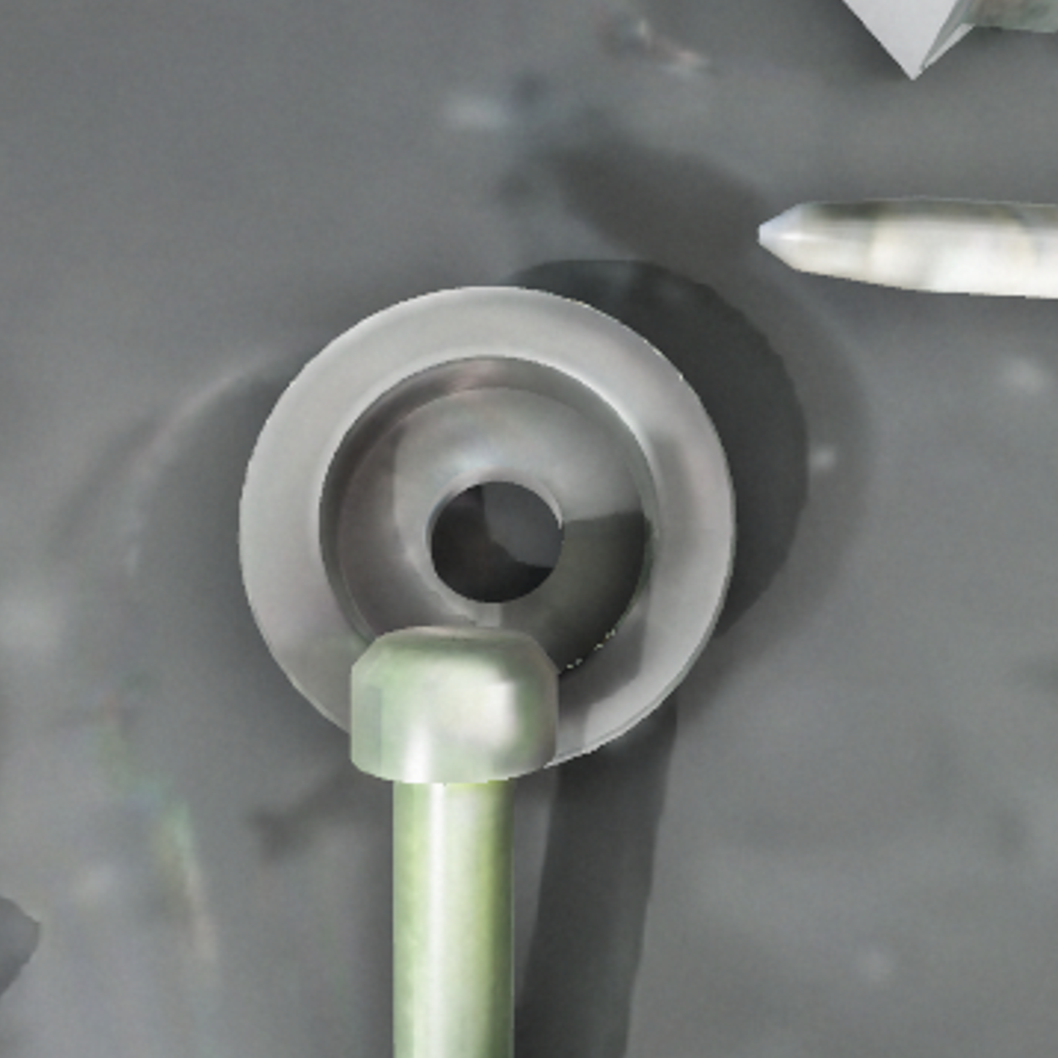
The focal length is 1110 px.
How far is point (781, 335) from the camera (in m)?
0.14
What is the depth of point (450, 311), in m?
0.12
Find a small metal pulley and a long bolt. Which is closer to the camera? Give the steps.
Small metal pulley: at (598, 438), depth ≈ 13.0 cm
Long bolt: at (456, 846), depth ≈ 9.8 cm
Compare the depths: 9.8 < 13.0
Closer to the camera: long bolt
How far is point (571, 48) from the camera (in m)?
0.15
